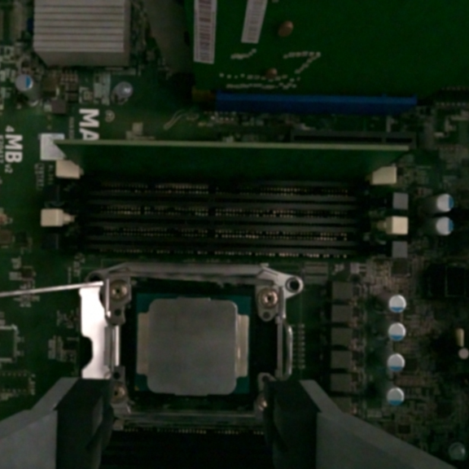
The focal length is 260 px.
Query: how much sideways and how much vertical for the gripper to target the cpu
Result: right by 0.008 meters; up by 0.009 meters
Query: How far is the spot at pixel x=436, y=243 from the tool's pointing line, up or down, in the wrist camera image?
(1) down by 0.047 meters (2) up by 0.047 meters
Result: (2) up by 0.047 meters
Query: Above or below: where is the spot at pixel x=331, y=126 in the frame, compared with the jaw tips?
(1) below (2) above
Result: (2) above
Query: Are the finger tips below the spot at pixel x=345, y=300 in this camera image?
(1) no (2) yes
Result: (2) yes
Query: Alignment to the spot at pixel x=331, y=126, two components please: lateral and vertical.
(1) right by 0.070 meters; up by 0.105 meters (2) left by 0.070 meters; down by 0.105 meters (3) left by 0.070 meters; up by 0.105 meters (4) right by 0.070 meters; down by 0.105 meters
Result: (1) right by 0.070 meters; up by 0.105 meters
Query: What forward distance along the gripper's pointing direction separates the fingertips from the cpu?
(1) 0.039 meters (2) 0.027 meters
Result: (1) 0.039 meters
